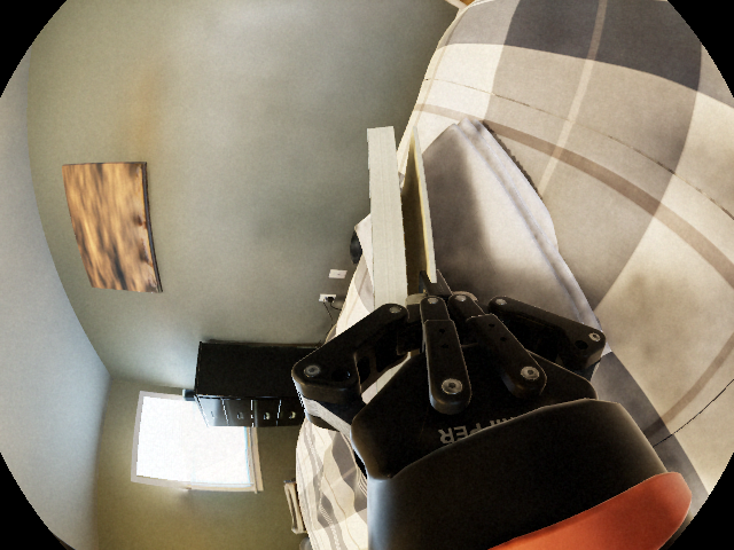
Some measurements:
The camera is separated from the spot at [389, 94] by 123.2 cm.
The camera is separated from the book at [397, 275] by 15.0 cm.
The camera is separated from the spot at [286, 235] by 161.2 cm.
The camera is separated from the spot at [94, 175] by 93.9 cm.
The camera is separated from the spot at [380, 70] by 113.7 cm.
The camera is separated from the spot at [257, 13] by 79.8 cm.
